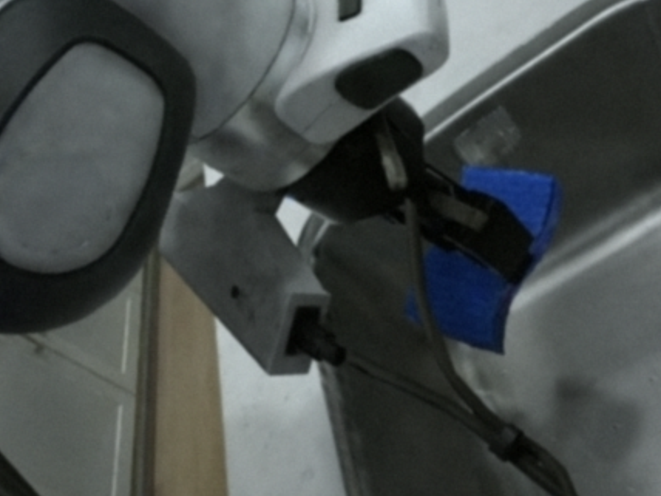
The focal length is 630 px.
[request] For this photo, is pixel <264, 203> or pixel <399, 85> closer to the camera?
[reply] pixel <399, 85>
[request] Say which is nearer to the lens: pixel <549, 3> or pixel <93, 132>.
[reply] pixel <93, 132>
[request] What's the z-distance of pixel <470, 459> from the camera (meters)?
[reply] about 0.602 m
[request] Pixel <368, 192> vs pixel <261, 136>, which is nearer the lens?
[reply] pixel <261, 136>
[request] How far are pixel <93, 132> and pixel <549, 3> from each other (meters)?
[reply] about 0.493 m
